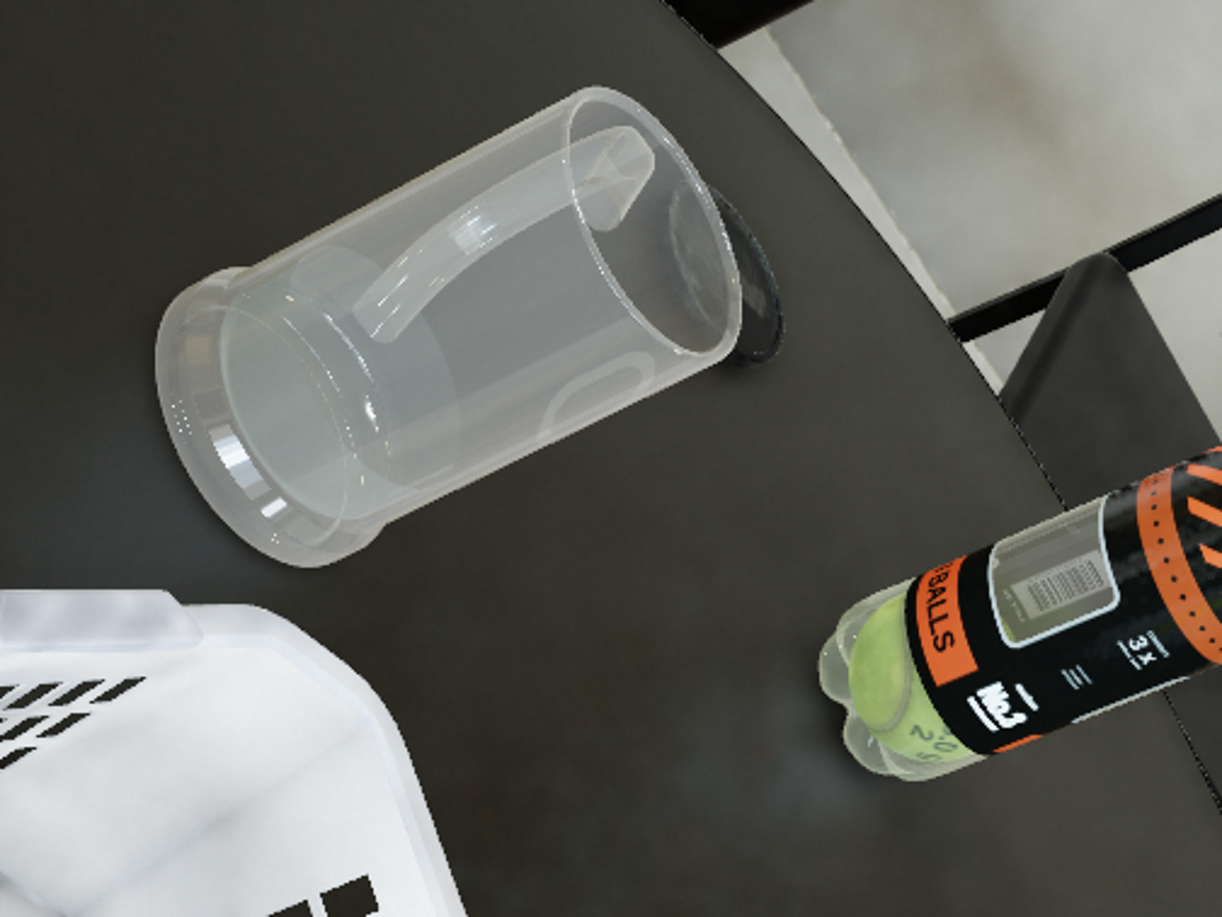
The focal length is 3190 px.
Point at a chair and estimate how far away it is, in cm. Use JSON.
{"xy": [1114, 365], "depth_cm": 255.0}
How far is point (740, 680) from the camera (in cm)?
116.1
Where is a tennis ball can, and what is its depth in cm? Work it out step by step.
Location: (1160, 588)
Edges: (1074, 509), (1149, 691)
Span in pixels = sqrt((1149 - 1074)**2 + (691 - 509)**2) = 197 px
Physical span ~ 7.2 cm
Depth = focal length * physical span / span in pixels = 3190 * 7.2 / 197 = 116.6 cm
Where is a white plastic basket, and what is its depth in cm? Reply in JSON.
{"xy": [214, 799], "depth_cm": 78.0}
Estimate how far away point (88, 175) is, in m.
0.938
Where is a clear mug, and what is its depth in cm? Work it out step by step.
Location: (284, 382)
Edges: (183, 463), (711, 198)
Span in pixels = sqrt((711 - 183)**2 + (463 - 198)**2) = 591 px
Physical span ~ 17.2 cm
Depth = focal length * physical span / span in pixels = 3190 * 17.2 / 591 = 92.8 cm
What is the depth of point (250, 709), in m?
0.758
